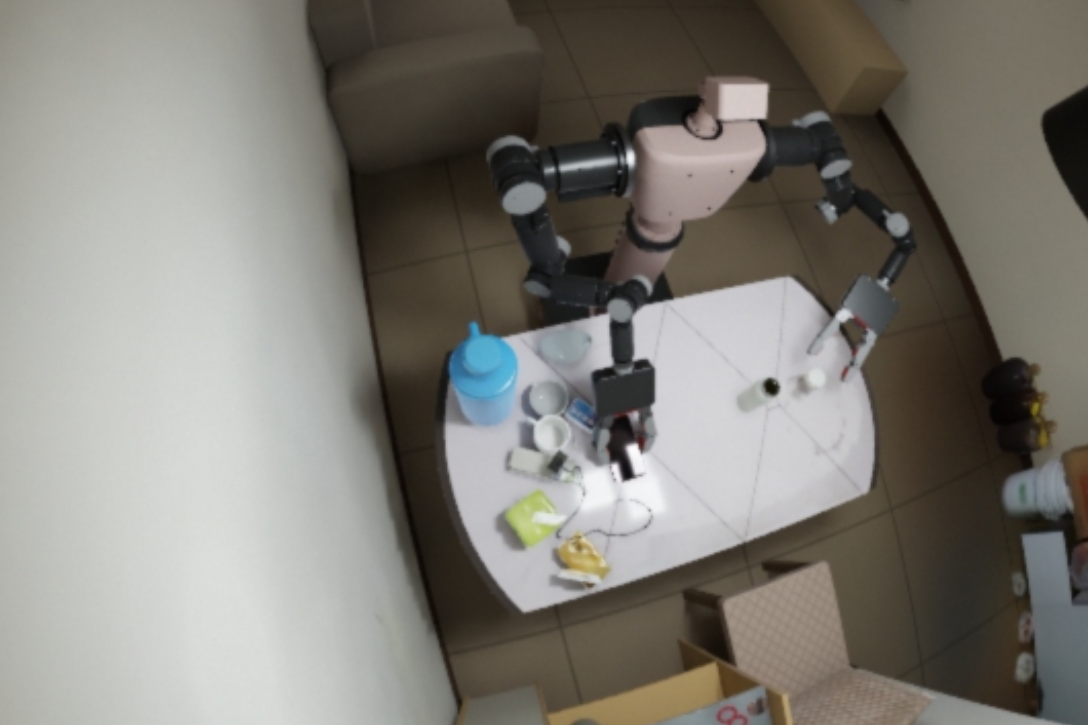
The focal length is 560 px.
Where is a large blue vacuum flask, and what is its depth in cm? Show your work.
Location: (493, 401)
Edge pixels: (449, 374), (517, 374)
Size in the image = 517 - 449 = 68 px
Physical size ≈ 14.0 cm
Depth = focal length * physical size / size in the image = 560 * 14.0 / 68 = 115.3 cm
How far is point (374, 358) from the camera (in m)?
2.112
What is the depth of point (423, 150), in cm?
233.0
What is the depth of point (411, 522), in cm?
200.6
